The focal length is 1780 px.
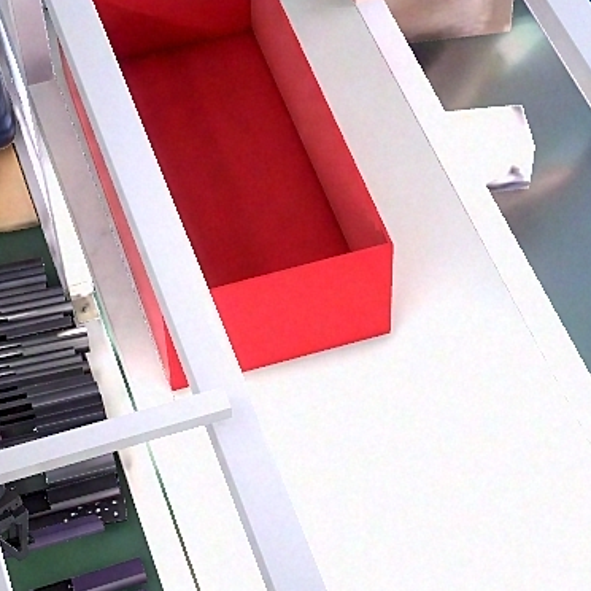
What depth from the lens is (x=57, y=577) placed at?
2.59 meters

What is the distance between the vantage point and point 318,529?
6.746 ft

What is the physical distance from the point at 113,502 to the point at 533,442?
77.3 centimetres

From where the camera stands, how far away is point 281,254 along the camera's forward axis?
230.9 cm

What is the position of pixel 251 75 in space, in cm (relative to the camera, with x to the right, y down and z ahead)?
(-6.2, -31.0, 251.6)

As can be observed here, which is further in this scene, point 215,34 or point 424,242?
point 215,34

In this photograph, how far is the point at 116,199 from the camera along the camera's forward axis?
88.18 inches

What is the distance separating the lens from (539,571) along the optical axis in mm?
2017

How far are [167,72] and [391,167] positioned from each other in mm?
360

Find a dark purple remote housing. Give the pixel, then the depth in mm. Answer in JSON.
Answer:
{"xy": [57, 533], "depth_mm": 2508}

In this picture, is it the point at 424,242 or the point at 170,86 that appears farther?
the point at 170,86

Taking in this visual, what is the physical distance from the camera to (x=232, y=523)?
81.26 inches

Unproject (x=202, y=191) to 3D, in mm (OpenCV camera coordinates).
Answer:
(-124, -139, 2381)

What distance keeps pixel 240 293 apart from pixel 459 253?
14.45 inches

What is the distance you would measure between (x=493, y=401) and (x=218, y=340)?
0.64 meters

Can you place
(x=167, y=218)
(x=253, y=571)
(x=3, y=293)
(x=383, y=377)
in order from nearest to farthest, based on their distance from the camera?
(x=167, y=218), (x=253, y=571), (x=383, y=377), (x=3, y=293)

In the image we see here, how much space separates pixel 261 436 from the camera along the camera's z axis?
60.78 inches

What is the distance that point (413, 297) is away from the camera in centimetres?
226.9
